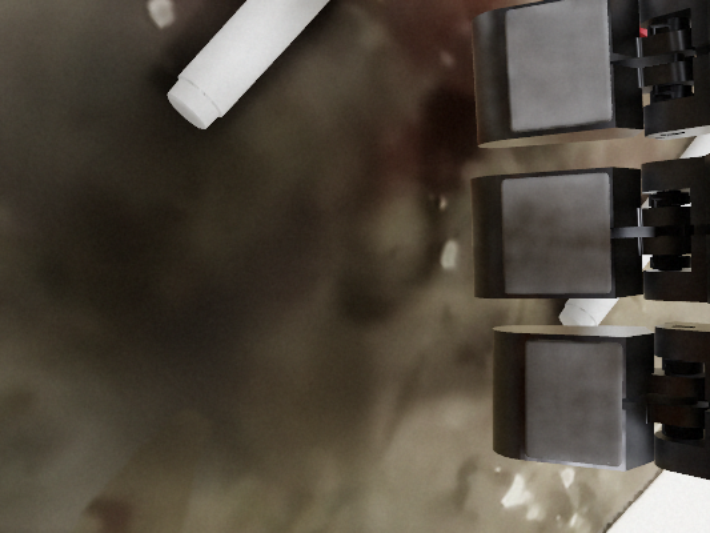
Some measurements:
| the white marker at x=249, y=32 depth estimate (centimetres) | 14 |
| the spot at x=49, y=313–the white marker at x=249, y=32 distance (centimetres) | 7 |
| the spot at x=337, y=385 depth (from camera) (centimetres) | 18 |
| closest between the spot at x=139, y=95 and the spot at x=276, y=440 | spot at x=139, y=95 |
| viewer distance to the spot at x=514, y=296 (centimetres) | 15 |
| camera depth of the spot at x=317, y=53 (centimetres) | 16 |
